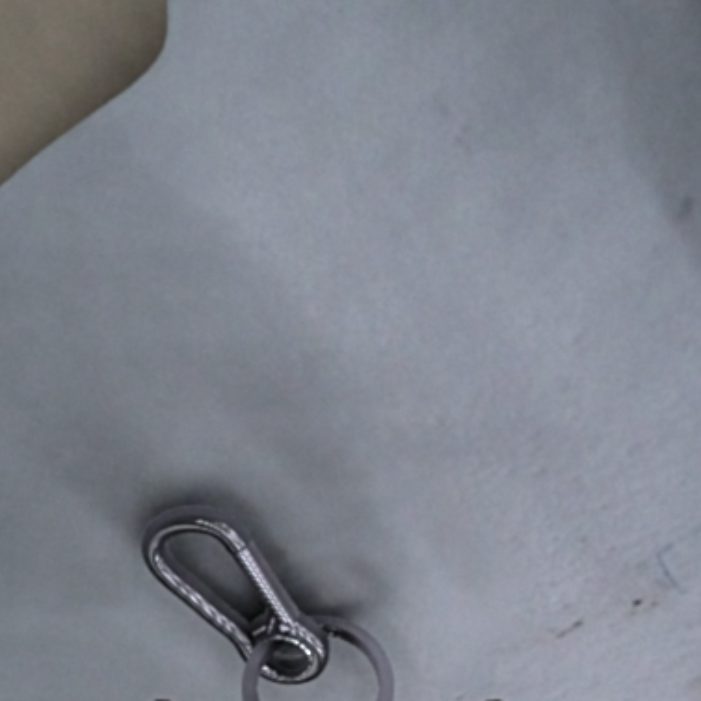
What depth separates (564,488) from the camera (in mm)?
110

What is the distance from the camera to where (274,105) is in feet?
0.27

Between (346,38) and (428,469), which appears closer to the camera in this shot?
(346,38)

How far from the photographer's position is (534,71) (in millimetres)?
84

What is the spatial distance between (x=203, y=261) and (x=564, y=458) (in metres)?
0.08

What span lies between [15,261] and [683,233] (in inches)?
4.53

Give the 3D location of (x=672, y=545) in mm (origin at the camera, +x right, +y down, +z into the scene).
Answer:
(68, 41, 116)

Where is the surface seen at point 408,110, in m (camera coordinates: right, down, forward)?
(0.009, -0.038, 0.085)

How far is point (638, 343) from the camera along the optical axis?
100mm

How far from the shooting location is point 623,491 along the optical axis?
11.1 centimetres

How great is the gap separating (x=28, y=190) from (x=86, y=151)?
0.01 meters

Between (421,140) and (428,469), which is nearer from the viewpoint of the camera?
(421,140)

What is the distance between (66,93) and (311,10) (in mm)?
52

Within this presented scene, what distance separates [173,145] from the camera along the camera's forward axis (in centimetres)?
8.4

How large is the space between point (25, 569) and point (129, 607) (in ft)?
0.08

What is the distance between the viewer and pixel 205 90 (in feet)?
0.27

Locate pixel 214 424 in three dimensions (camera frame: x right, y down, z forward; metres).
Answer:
(-0.026, 0.014, 0.101)

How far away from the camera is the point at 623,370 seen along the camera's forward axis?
0.10 m

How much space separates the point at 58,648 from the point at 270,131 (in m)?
0.12

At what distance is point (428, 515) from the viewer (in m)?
0.11
